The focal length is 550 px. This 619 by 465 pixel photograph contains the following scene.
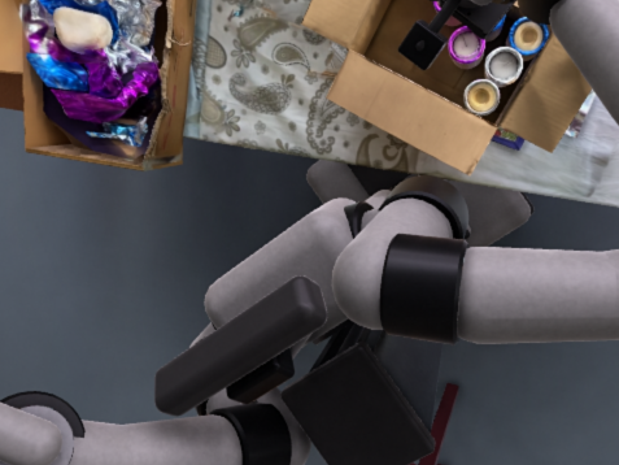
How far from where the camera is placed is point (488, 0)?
0.52 m

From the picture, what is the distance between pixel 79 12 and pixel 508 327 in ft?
2.85

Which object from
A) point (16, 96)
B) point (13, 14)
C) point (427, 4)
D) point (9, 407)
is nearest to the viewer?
point (9, 407)

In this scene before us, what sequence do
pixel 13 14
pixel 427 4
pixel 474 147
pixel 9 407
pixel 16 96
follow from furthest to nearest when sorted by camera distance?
pixel 16 96 > pixel 13 14 > pixel 427 4 > pixel 474 147 > pixel 9 407

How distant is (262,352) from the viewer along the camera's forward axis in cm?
44.8

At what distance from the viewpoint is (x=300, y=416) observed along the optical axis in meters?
0.58

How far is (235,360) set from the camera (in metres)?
0.45

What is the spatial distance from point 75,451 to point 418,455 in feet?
1.02

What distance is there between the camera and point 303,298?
17.00 inches

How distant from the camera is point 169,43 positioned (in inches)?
34.71

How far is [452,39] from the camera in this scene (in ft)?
2.52

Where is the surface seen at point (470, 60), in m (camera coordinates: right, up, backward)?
(0.230, 0.245, -0.767)

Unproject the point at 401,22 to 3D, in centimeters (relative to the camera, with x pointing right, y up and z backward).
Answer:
(15.2, 34.4, -88.5)

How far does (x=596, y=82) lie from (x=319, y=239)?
11.30 inches

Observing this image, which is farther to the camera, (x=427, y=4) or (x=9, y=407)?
(x=427, y=4)

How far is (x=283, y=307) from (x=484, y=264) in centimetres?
16.1

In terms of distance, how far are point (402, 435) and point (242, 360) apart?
0.20 metres

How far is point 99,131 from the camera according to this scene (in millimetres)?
998

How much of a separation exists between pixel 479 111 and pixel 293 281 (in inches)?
18.73

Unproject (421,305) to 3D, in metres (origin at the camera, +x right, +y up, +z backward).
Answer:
(0.088, -0.057, -0.432)

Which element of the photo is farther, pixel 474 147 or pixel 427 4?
pixel 427 4

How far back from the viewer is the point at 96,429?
484mm

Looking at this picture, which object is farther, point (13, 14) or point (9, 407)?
point (13, 14)
